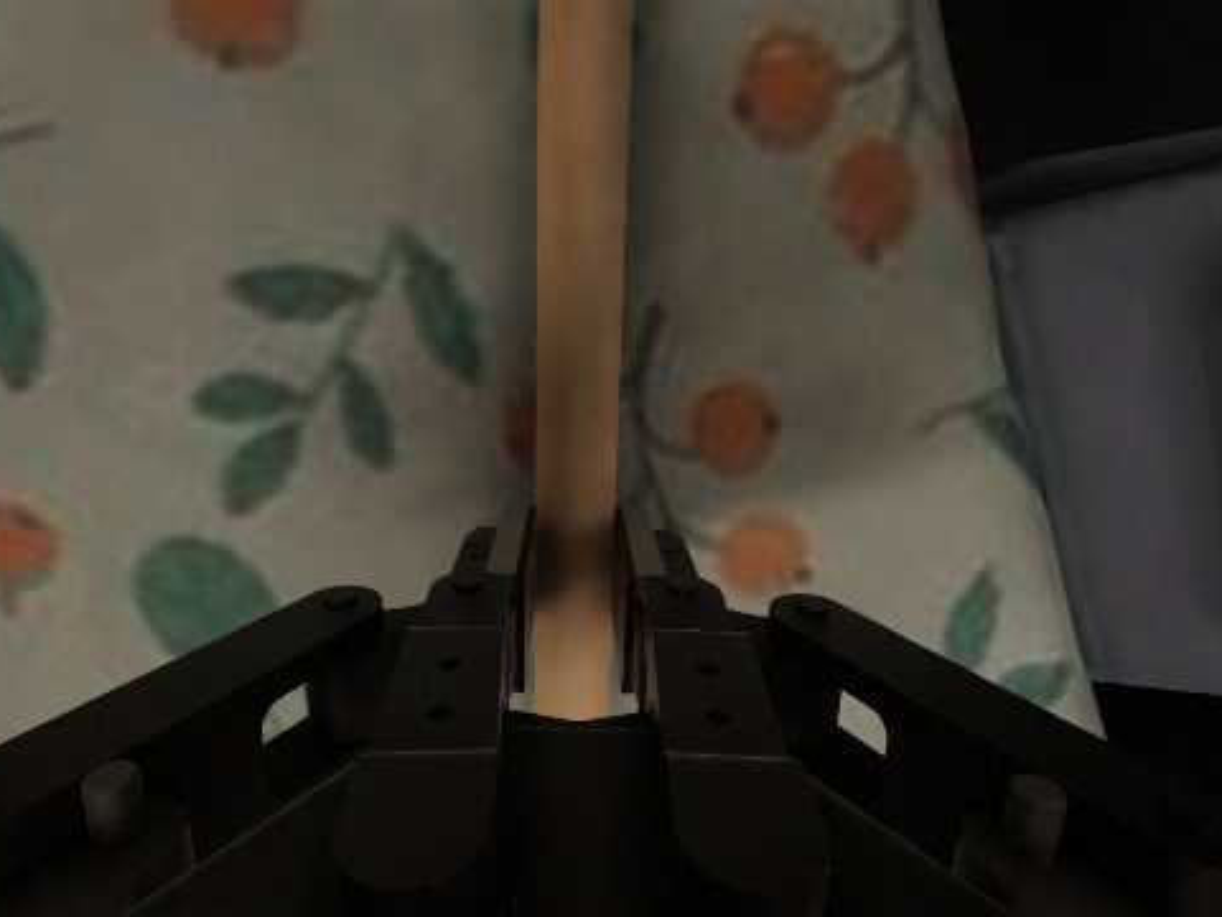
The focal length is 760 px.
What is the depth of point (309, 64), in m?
0.146
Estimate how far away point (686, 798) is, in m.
0.062
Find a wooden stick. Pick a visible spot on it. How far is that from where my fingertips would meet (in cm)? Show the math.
Where the fingertips would meet: at (574, 562), depth ≈ 15.5 cm
Wooden stick: at (589, 100), depth ≈ 12.7 cm
Forward = object depth - fingertip depth = 12.7 - 15.5 = -2.8 cm
Right of the fingertips ≈ 0.3 cm
Down from the fingertips ≈ -8.1 cm
Straight-line distance = √(forward² + right² + down²) = √((-2.8)² + 0.3² + (-8.1)²) = 8.6 cm
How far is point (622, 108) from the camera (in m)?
0.130
